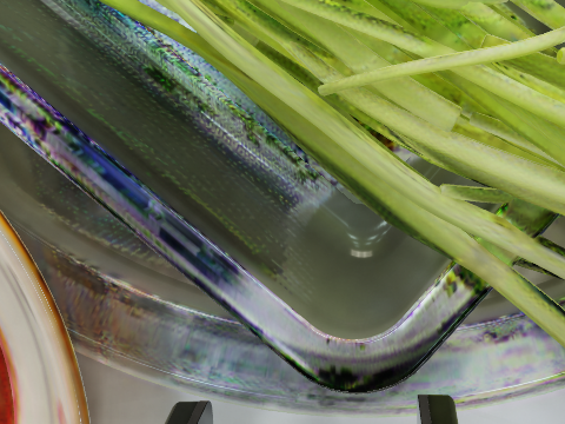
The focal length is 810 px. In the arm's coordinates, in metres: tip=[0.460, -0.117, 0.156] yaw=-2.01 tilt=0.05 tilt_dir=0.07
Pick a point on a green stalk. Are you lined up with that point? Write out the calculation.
Green stalk: at (538, 251)
Going straight down, the gripper lands at: (341, 323)
Error right in the picture ~ 0.055 m
Error up in the picture ~ 0.024 m
Picture right, in the arm's axes = (cos(yaw), sin(yaw)) = (cos(-2.01), sin(-2.01)) = (-0.425, -0.905)
Picture up, in the arm's axes = (-sin(yaw), cos(yaw)) = (0.905, -0.425)
Move = error right * picture right + error up * picture up = 0.055 * (-0.425, -0.905) + 0.024 * (0.905, -0.425) = (-0.002, -0.060) m
New position = tip + move = (0.460, -0.117) + (-0.002, -0.060) = (0.458, -0.177) m
Distance to move = sqrt((-0.002)**2 + (-0.060)**2) = 0.060 m
Lined up (within 0.02 m)? 0.060 >= 0.02, so no
